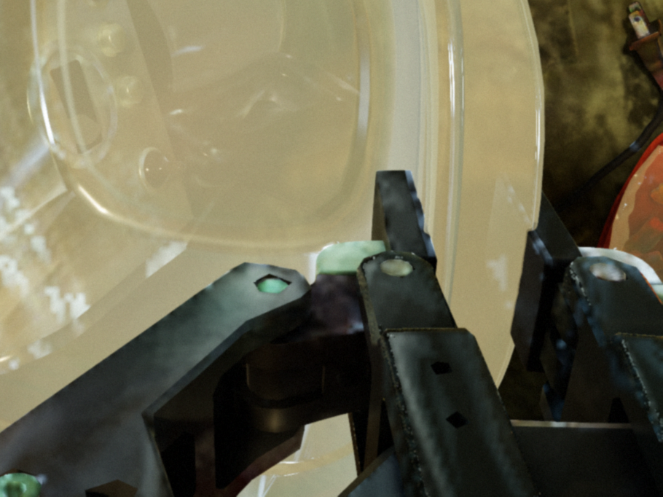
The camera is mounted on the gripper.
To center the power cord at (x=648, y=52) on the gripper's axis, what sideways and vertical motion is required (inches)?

Right: 6.6 inches, then down: 2.3 inches.

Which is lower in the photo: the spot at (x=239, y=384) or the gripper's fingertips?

The spot at (x=239, y=384).

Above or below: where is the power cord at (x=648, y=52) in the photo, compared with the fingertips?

Above.

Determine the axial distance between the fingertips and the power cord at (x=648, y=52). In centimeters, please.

Around 32.7 centimeters.

